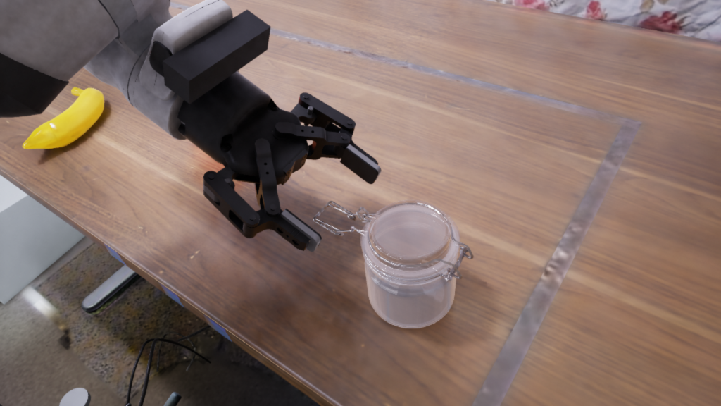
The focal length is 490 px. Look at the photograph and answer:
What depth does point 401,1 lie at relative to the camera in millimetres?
924

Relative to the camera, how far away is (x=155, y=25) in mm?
409

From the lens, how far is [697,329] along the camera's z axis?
0.409 metres

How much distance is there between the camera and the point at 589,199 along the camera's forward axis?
52.3 centimetres

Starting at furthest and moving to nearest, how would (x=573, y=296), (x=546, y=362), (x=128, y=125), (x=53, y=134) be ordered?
(x=128, y=125) → (x=53, y=134) → (x=573, y=296) → (x=546, y=362)

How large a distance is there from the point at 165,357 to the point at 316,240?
1.216 meters

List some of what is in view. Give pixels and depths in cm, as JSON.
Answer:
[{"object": "clear jar", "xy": [410, 287], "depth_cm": 38.9}, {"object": "yellow banana", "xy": [86, 107], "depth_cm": 68.9}]

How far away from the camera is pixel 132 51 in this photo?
0.403 m

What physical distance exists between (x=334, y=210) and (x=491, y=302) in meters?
0.195

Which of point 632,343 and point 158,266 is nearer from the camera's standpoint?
point 632,343

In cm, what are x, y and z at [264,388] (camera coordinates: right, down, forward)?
(-25.8, 49.5, 131.8)

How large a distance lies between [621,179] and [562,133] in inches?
3.77

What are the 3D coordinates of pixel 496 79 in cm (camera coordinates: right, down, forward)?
(19.5, -17.7, 70.6)

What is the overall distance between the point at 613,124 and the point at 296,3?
63.0 cm

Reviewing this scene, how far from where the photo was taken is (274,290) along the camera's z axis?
0.474 metres

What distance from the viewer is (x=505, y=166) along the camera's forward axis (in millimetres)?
572

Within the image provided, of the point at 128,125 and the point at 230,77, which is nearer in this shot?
the point at 230,77

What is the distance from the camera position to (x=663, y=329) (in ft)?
1.349
